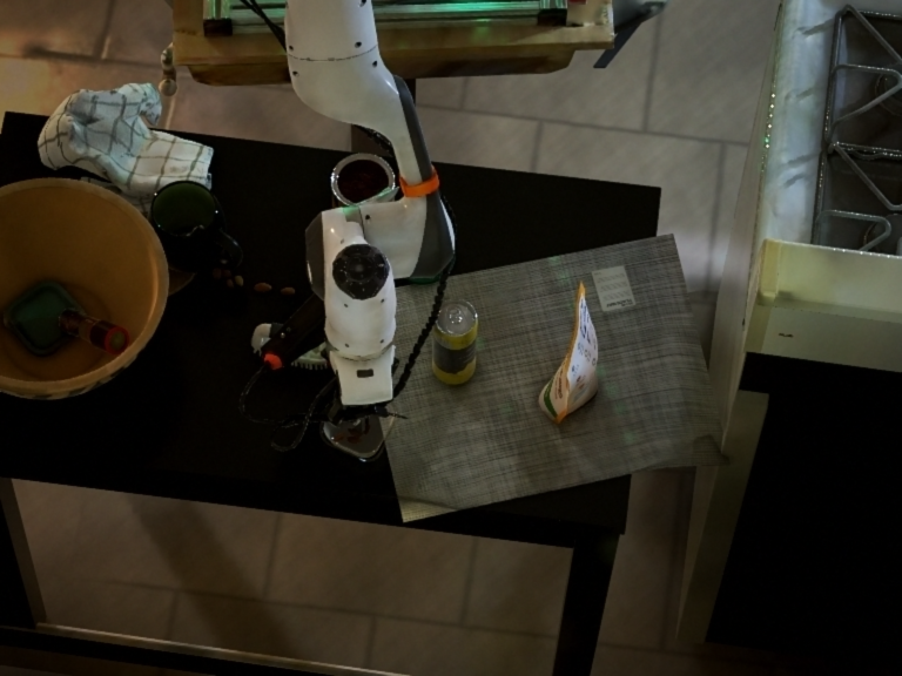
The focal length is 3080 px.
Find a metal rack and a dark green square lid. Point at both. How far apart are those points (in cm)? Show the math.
Metal rack: at (863, 176), depth ≈ 397.0 cm
Dark green square lid: at (25, 323), depth ≈ 405.5 cm
Offset in the image plane ≈ 110.9 cm
Depth offset = 405.5 - 397.0 = 8.5 cm
Total distance = √(offset in the image plane² + depth offset²) = √(110.9² + 8.5²) = 111.2 cm
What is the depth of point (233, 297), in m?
4.101
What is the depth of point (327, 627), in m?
4.685
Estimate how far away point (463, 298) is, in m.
4.104
